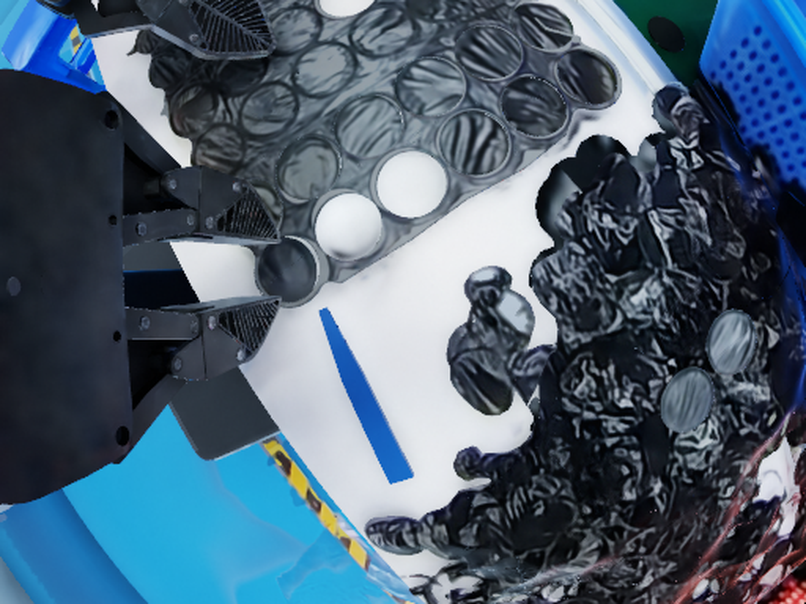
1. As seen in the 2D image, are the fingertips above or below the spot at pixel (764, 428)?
The fingertips appear above the spot at pixel (764, 428) in the 2D image.
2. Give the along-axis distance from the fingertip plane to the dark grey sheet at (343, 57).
Roughly 1.1 inches ahead of the tips.
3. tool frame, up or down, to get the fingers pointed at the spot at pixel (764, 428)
In the tool frame, pointing straight at the spot at pixel (764, 428) requires the gripper to move down.
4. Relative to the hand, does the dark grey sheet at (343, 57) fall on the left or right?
Right, I think.
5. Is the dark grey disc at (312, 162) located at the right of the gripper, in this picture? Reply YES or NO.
YES.
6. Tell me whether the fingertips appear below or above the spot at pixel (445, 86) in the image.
In the image, the fingertips are below the spot at pixel (445, 86).
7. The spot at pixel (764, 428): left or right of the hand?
That's right.
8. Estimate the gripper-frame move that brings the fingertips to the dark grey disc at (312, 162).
Move the gripper 0.7 inches to the right, 2.6 inches up and 1.0 inches forward.
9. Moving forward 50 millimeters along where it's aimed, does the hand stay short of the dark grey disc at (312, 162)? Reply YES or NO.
NO.
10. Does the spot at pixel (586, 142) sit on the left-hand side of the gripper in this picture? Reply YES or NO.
NO.
